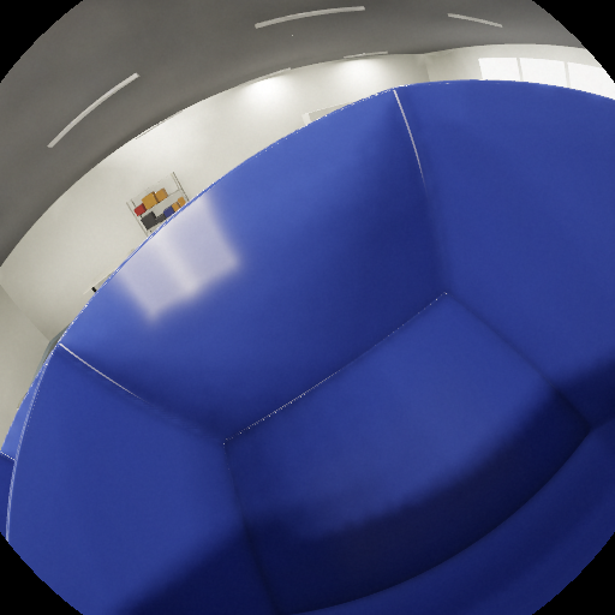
farther one between pixel (x=346, y=411) and pixel (x=377, y=458) = pixel (x=346, y=411)
depth reading for pixel (x=569, y=285) (centimeters) = 13.8
pixel (x=497, y=228) z distance from camera (centimeters) = 19.5
est. distance pixel (x=377, y=458) to pixel (x=421, y=139) (centimeters) = 35.7
